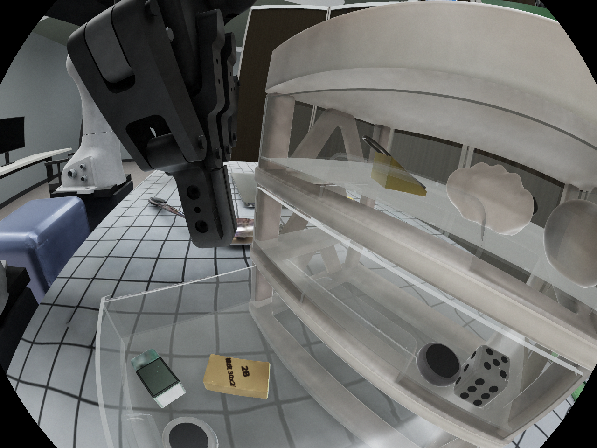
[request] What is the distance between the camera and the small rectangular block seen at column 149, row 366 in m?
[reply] 0.092 m
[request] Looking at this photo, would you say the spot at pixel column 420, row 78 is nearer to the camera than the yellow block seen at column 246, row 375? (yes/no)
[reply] Yes
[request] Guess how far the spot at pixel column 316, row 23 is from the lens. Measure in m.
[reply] 0.964 m
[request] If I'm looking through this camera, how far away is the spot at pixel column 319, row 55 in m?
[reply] 0.077 m
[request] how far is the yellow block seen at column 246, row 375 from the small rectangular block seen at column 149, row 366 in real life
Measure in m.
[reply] 0.058 m
